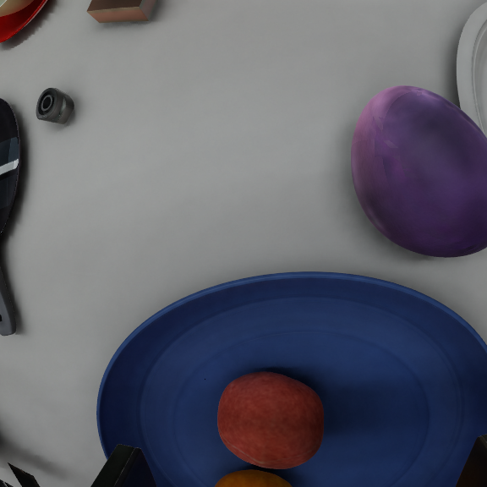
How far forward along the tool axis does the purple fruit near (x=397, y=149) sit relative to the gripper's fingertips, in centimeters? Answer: 4.4 centimeters.
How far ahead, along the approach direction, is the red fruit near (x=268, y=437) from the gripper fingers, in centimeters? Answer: 4.0 centimeters.
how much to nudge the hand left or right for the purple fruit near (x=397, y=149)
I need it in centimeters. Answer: 3.4 centimeters to the right.
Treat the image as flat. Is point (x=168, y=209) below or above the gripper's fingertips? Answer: Above.
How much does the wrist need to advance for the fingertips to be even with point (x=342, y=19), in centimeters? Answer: 10.1 centimeters.
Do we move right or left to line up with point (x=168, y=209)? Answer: Left.
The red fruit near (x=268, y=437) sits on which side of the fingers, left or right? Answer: Left.
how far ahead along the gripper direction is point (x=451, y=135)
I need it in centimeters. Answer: 3.5 centimeters.
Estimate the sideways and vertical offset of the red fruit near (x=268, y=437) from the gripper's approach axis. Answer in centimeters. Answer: 1.4 centimeters to the left, 3.1 centimeters down.
